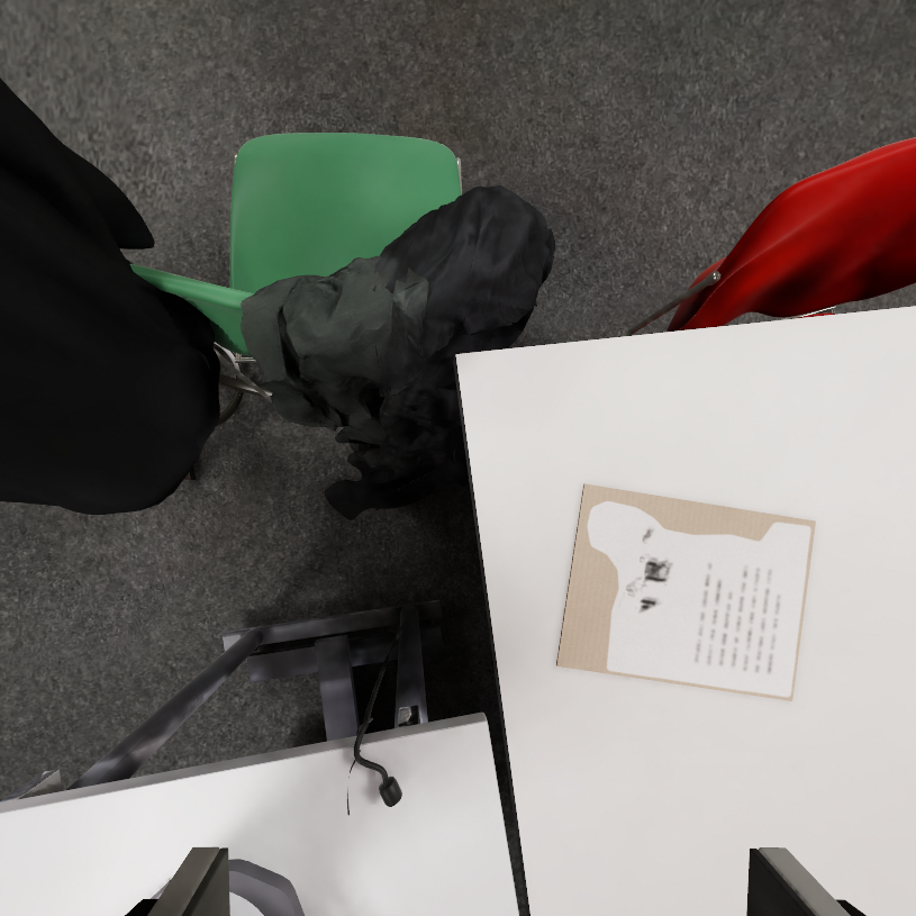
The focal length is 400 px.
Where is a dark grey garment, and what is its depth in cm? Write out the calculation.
Position in the image: (336, 354)
Edges: (261, 382), (421, 337)
Size in pixels = √((421 − 261)² + (382 − 337)²) = 166 px
True size ≈ 19.1 cm
Depth = focal length × true size ÷ size in pixels = 400 × 19.1 ÷ 166 = 46.0 cm
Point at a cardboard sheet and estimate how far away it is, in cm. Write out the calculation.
Position in the image: (629, 593)
Edges: (570, 574), (804, 610)
Size in pixels = √((804 − 570)² + (610 − 574)²) = 237 px
True size ≈ 28.9 cm
Depth = focal length × true size ÷ size in pixels = 400 × 28.9 ÷ 237 = 48.8 cm
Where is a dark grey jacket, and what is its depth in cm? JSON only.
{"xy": [488, 233], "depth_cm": 44.7}
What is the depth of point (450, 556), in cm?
119.5
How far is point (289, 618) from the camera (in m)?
1.168
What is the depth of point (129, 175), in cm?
118.6
